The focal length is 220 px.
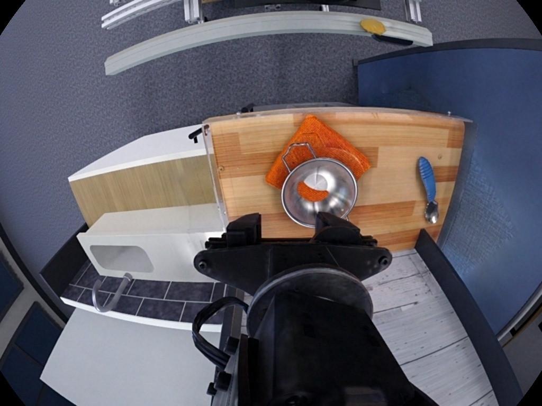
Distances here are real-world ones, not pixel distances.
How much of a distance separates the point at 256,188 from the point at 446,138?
0.308 m

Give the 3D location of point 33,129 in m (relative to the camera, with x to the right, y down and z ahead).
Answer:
(-1.491, -0.461, 0.734)

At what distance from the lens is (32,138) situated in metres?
0.757

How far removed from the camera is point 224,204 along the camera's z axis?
31.0cm

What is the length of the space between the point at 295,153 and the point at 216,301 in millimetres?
214

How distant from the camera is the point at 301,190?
0.951 feet

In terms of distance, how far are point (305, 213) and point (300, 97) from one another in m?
0.638

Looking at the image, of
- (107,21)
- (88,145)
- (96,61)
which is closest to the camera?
(107,21)

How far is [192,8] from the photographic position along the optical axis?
0.645ft

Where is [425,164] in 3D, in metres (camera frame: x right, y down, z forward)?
(0.228, -0.057, 0.264)

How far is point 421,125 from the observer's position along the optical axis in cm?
24.9

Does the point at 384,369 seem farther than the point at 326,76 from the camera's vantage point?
No

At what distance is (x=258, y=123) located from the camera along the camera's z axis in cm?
25.6

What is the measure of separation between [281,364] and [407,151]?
0.326 m

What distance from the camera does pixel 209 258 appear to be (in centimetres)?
10.1

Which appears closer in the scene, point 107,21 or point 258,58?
point 107,21

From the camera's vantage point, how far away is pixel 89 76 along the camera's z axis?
0.661m

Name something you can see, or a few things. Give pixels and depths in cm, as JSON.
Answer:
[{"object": "white cabinet", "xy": [148, 144], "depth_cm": 55.4}, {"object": "spoon", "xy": [424, 162], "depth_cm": 26.5}, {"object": "silver wok style pan", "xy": [340, 197], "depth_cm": 28.6}]
